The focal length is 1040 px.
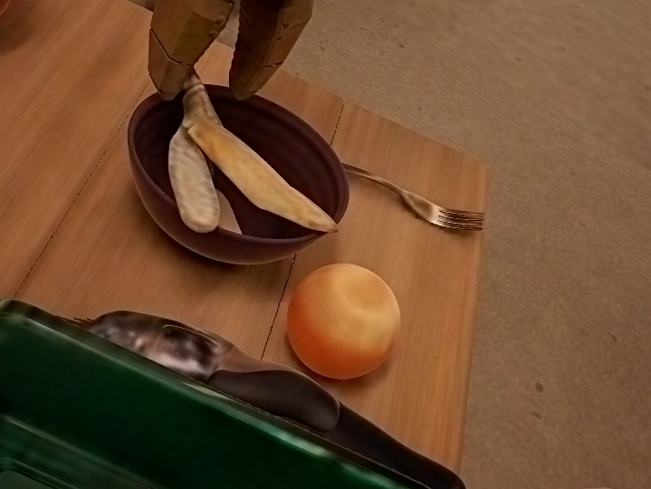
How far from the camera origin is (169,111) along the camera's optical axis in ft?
2.40

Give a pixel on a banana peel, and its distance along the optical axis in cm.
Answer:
(190,194), 65.1 cm

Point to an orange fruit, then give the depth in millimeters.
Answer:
(336, 336), 636 millimeters

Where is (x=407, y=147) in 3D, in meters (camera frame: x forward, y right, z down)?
(0.905, 0.071, -0.084)

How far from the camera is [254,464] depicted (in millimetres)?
546

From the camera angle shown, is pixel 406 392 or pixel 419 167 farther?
pixel 419 167

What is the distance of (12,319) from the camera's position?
20.52 inches

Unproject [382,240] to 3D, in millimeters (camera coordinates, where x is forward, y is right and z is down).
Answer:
(800, 44, -3)

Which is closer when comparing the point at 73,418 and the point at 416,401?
the point at 73,418

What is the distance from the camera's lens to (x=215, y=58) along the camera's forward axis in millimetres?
889

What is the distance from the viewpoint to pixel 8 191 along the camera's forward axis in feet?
2.25

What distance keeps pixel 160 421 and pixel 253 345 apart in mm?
139

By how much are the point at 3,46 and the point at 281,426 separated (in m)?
0.42

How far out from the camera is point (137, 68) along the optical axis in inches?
32.91

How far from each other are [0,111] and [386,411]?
0.34m

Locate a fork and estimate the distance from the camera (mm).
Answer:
(451, 217), 846 mm

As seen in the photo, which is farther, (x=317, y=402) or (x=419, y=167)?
(x=419, y=167)

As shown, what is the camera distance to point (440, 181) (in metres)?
0.89

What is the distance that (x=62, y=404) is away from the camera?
0.55 meters

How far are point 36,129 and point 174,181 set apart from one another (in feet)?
0.48
